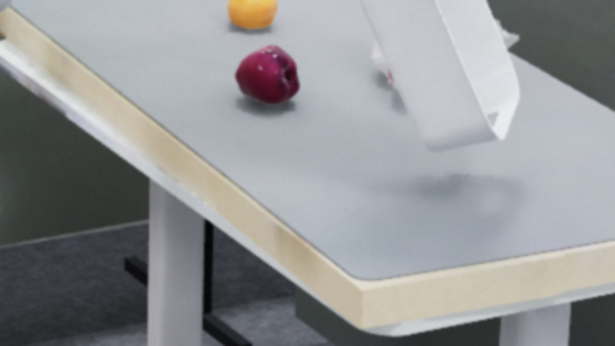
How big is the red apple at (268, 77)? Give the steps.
Real size ≈ 8.3 cm
Opposite edges: (241, 91), (295, 64)
Size in the image = sqrt((295 - 241)^2 + (91 - 64)^2) = 60 px
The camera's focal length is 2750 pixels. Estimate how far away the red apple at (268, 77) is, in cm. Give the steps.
Depth = focal length * real size / size in the image = 2750 * 8.3 / 60 = 380.4 cm
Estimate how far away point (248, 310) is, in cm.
503.2
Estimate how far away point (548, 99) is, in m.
3.784
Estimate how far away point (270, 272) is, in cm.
520.5
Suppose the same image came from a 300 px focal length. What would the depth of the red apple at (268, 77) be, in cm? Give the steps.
Depth = focal length * real size / size in the image = 300 * 8.3 / 60 = 41.5 cm
